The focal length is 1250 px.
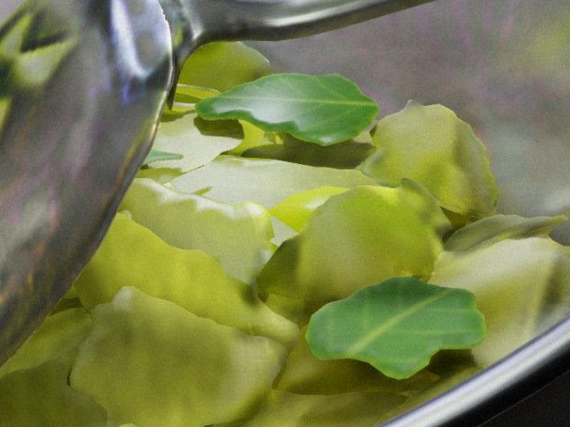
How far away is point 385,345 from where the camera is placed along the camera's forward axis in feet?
0.759

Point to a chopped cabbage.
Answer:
(337, 237)

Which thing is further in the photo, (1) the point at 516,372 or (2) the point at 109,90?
(2) the point at 109,90

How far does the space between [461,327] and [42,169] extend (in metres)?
0.083

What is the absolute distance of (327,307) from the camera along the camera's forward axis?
23.9cm

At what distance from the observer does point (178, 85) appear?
1.061 feet

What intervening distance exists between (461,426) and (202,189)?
16.0 centimetres

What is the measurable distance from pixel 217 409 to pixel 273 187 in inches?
2.68

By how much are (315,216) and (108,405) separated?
0.198 ft

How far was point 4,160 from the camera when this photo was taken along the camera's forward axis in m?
0.237

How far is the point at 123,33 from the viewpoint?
231mm

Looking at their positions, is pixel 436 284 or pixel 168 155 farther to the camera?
pixel 168 155

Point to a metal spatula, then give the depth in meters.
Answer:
(17,242), 0.224 meters

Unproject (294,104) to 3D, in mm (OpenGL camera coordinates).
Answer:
(2, 27, -314)

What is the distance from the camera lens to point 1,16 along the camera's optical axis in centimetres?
38.3

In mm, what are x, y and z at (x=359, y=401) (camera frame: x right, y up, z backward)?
(14, -36, -242)

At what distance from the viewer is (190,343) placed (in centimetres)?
24.6

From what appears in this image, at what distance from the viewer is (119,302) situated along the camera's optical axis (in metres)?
0.245

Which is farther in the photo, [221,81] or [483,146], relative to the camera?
[221,81]
